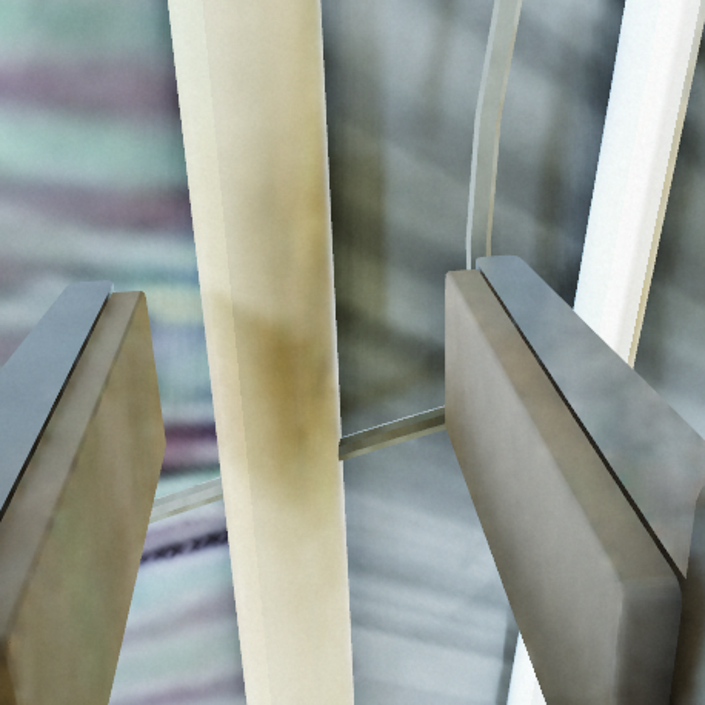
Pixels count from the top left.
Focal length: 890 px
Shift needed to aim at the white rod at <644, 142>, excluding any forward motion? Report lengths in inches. 1.4 inches right, then 0.8 inches up.
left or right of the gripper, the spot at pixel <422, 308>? Right.
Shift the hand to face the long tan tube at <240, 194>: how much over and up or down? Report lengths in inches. 0.2 inches left, then 0.6 inches up.
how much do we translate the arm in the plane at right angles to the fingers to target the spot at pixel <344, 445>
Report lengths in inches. 0.2 inches right, then 0.6 inches down.
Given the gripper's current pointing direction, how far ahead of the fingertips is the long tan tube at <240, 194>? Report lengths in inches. 0.2 inches.
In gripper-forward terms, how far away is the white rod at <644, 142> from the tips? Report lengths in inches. 0.4 inches.
